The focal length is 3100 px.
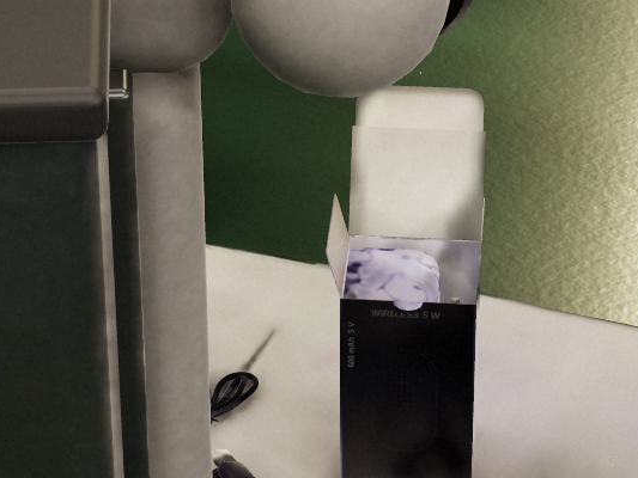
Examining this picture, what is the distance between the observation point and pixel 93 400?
3.485ft

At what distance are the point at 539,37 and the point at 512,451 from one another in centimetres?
43.7

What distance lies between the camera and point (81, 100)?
0.992 meters

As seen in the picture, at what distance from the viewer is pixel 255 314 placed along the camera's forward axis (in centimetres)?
170.0

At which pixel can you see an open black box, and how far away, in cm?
(396, 420), 154.6 cm

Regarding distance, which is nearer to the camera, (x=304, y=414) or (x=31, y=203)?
(x=31, y=203)

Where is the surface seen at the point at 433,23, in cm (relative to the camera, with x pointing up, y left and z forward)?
(7.7, -4.1, 109.9)

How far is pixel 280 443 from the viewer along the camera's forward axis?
1.604m

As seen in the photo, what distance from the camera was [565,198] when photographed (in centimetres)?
180.7

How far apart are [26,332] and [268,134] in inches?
32.70

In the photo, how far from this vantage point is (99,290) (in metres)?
1.039

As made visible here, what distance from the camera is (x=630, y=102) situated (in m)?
1.896

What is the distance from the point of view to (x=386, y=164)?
60.98 inches

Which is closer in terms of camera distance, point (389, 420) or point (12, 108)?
point (12, 108)

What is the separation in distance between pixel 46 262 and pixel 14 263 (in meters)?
0.010

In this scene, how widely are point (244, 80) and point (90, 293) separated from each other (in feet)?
2.923

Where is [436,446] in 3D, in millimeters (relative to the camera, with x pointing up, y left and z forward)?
(-104, -59, 1553)

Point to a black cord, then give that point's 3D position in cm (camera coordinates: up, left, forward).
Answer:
(216, 409), at (-8.9, 5.4, 162.2)

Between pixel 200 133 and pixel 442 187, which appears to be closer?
pixel 200 133
